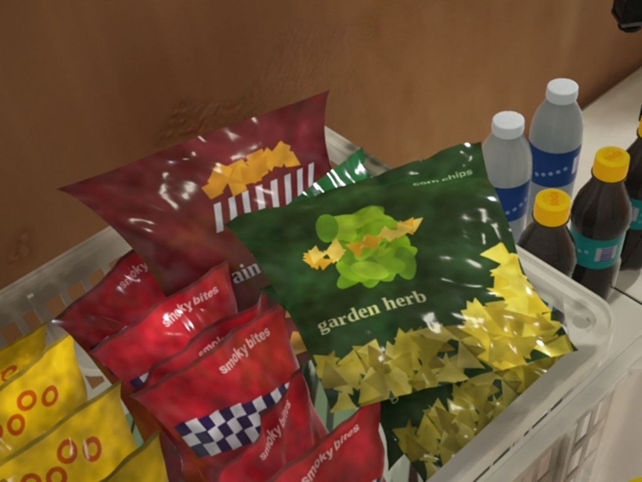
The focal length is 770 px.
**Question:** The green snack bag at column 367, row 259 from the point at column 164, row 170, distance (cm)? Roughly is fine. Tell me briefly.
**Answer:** 18 cm

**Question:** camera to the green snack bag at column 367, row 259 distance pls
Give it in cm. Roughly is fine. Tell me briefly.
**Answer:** Estimated at 45 cm.

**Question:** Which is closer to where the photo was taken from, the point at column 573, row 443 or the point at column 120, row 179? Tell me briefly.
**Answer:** The closer one is the point at column 573, row 443.

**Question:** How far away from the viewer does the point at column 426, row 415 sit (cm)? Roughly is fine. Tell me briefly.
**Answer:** It's about 45 cm away.

